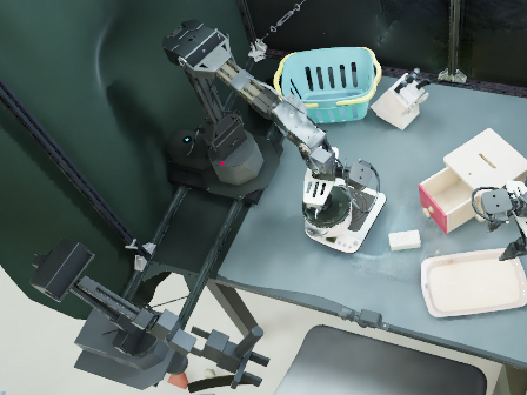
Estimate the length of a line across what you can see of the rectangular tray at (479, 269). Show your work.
Actual span ≈ 23.4 cm
Opposite edges: (422, 289), (525, 276)
Span in the image = √((525 - 422)² + (289 - 276)²) = 104 px
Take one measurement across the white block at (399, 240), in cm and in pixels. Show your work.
Actual span ≈ 7.2 cm
Opposite edges: (389, 242), (419, 238)
Span in the image = √((419 - 389)² + (242 - 238)²) = 30 px
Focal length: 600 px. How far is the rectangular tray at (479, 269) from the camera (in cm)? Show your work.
Distance = focal length × actual span / span in the image = 600 × 23.4 / 104 = 135.0 cm
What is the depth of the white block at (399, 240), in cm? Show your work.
Distance = focal length × actual span / span in the image = 600 × 7.2 / 30 = 144.0 cm
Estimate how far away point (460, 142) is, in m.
1.58
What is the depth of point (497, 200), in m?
1.07
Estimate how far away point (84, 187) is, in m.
1.22
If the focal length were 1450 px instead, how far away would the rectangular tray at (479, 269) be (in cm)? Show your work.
Distance = focal length × actual span / span in the image = 1450 × 23.4 / 104 = 326.2 cm
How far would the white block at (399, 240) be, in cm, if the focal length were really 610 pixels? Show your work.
Distance = focal length × actual span / span in the image = 610 × 7.2 / 30 = 146.4 cm
